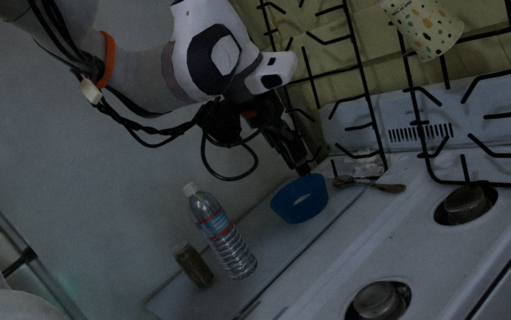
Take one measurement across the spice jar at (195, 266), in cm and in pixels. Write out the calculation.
Actual size: about 4.1 cm
Opposite edges: (185, 274), (204, 261)
Size in pixels = sqrt((204 - 185)^2 + (274 - 261)^2) = 23 px
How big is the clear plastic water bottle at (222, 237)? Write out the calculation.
Actual size: about 17.6 cm
Opposite edges: (193, 194), (249, 276)
Size in pixels = sqrt((249 - 193)^2 + (276 - 194)^2) = 99 px
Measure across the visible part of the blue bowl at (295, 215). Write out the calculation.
Actual size: about 10.6 cm
Opposite edges: (277, 214), (325, 185)
Size in pixels = sqrt((325 - 277)^2 + (214 - 185)^2) = 56 px
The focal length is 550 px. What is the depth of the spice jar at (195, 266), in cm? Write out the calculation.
Depth = focal length * actual size / size in pixels = 550 * 4.1 / 23 = 98.0 cm
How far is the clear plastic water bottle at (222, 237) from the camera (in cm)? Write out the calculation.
Depth = focal length * actual size / size in pixels = 550 * 17.6 / 99 = 97.8 cm
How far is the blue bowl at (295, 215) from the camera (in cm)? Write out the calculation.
Depth = focal length * actual size / size in pixels = 550 * 10.6 / 56 = 104.1 cm
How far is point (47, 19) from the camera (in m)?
0.576
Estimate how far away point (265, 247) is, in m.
1.043
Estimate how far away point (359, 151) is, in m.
1.170
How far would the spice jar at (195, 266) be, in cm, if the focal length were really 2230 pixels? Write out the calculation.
Depth = focal length * actual size / size in pixels = 2230 * 4.1 / 23 = 397.5 cm
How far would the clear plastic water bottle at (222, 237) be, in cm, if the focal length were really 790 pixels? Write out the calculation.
Depth = focal length * actual size / size in pixels = 790 * 17.6 / 99 = 140.4 cm
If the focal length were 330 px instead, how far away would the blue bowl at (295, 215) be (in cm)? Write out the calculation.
Depth = focal length * actual size / size in pixels = 330 * 10.6 / 56 = 62.5 cm
